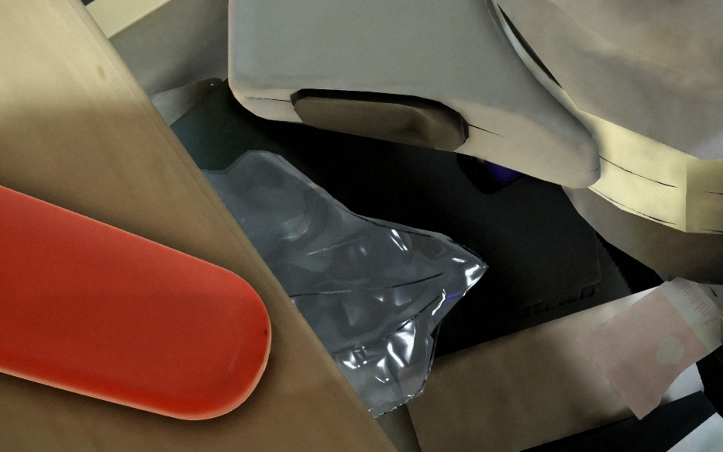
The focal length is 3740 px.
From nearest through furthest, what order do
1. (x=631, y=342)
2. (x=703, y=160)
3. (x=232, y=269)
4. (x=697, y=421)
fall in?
(x=703, y=160)
(x=631, y=342)
(x=232, y=269)
(x=697, y=421)

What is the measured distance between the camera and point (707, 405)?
104.5 cm

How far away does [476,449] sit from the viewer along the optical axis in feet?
3.471

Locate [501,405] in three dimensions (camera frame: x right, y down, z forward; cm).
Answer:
(4.0, 5.1, 105.9)

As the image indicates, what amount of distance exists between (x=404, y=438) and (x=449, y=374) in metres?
0.022

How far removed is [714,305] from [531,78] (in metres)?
0.213

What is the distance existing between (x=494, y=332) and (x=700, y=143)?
1.611ft

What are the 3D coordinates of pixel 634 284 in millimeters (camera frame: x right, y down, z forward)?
(79, 17, 1082)

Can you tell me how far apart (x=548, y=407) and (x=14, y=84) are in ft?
0.749

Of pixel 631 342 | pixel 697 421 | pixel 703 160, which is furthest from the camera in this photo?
pixel 697 421

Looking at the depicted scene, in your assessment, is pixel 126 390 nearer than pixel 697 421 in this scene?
Yes

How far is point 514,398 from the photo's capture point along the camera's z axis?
1.058 m

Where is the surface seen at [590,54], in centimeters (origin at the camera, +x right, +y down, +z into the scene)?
(3.6, -2.7, 58.6)

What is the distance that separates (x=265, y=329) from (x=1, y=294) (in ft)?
0.200

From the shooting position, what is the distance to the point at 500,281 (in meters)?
1.068

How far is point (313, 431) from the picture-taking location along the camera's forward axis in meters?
0.864

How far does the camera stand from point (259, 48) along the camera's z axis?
634 mm

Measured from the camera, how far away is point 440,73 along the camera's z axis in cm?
62.0

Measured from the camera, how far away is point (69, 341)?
855mm

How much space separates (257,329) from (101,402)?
4.3 centimetres

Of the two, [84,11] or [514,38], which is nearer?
[514,38]

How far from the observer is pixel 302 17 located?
0.633 m
